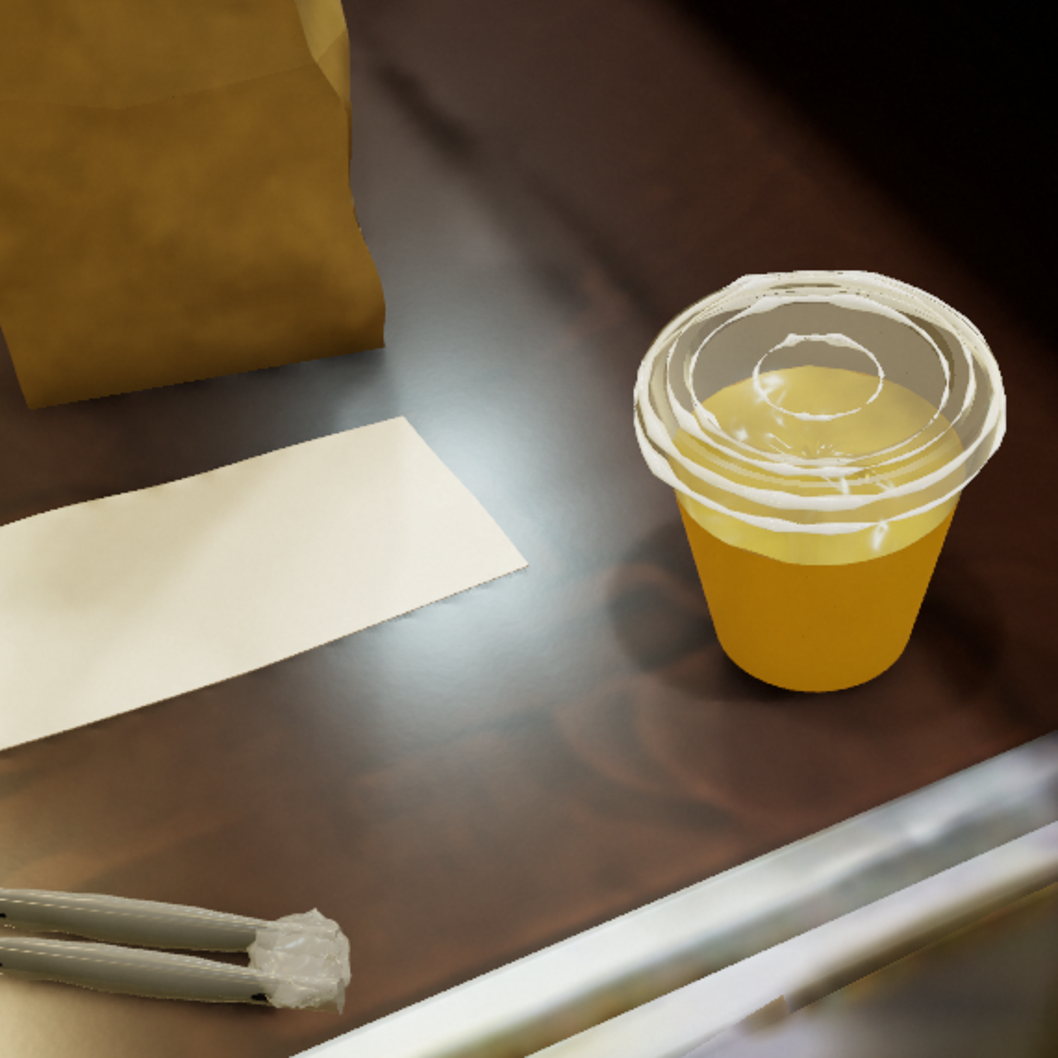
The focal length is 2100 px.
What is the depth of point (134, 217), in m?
0.604
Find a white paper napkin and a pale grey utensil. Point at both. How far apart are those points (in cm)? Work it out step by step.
White paper napkin: pixel (173, 617), depth ~ 57.1 cm
Pale grey utensil: pixel (282, 960), depth ~ 47.8 cm
Difference across the image ~ 8.3 cm
Depth difference = 57.1 - 47.8 = 9.3 cm
Total distance = sqrt(difference across the image**2 + depth difference**2) = sqrt(8.3**2 + 9.3**2) = 12.5 cm
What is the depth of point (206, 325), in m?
0.636
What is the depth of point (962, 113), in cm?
73.6
